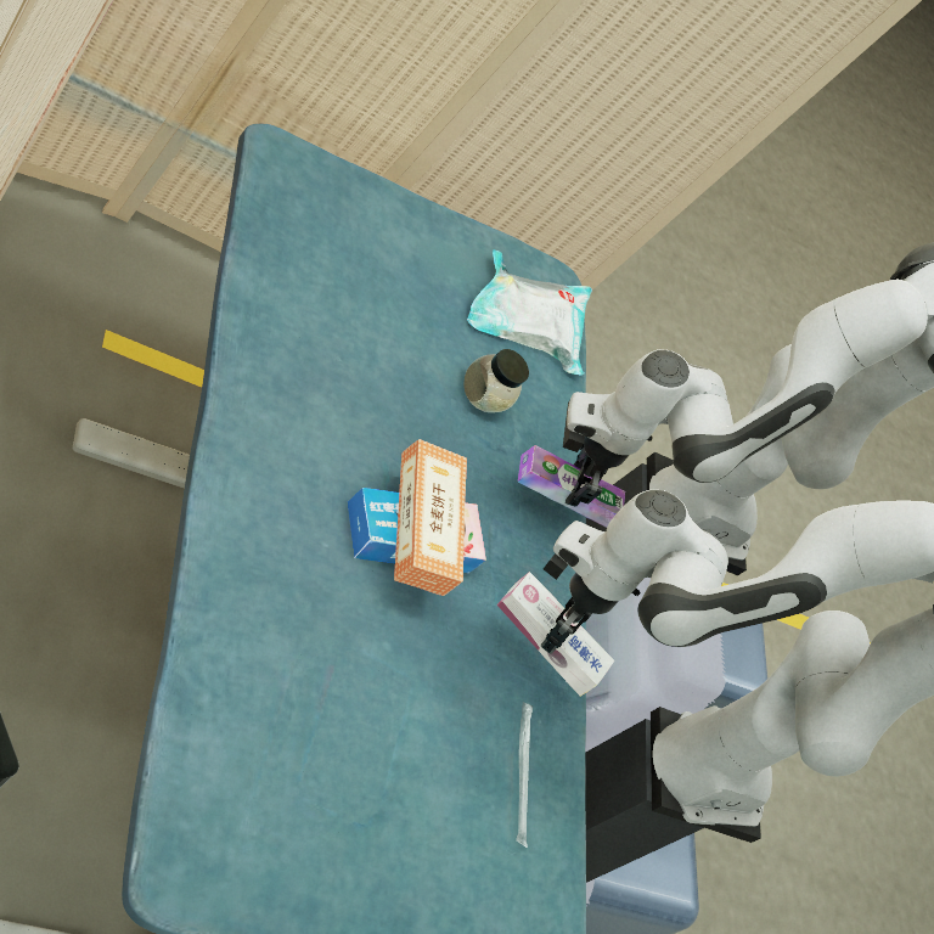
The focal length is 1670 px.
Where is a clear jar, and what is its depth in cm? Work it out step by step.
Location: (484, 386)
Opposite edges: (471, 363), (507, 408)
Size in pixels = sqrt((507 - 471)^2 + (408 - 363)^2) = 58 px
Real size ≈ 9.6 cm
Depth = focal length * real size / size in pixels = 1670 * 9.6 / 58 = 276.4 cm
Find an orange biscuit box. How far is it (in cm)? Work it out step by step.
Location: (445, 474)
Opposite edges: (397, 515), (464, 519)
Size in pixels = sqrt((464 - 397)^2 + (519 - 515)^2) = 67 px
Real size ≈ 10.1 cm
Depth = focal length * real size / size in pixels = 1670 * 10.1 / 67 = 251.7 cm
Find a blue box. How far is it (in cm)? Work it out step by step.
Location: (369, 532)
Opposite edges: (370, 560), (374, 489)
Size in pixels = sqrt((374 - 370)^2 + (560 - 489)^2) = 71 px
Real size ≈ 10.7 cm
Depth = focal length * real size / size in pixels = 1670 * 10.7 / 71 = 251.7 cm
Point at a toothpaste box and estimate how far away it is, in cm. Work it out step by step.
Location: (573, 664)
Opposite edges: (510, 587), (599, 680)
Size in pixels = sqrt((599 - 510)^2 + (680 - 587)^2) = 129 px
Real size ≈ 19.5 cm
Depth = focal length * real size / size in pixels = 1670 * 19.5 / 129 = 252.4 cm
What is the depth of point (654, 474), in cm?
294.0
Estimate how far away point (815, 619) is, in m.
2.464
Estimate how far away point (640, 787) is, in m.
2.635
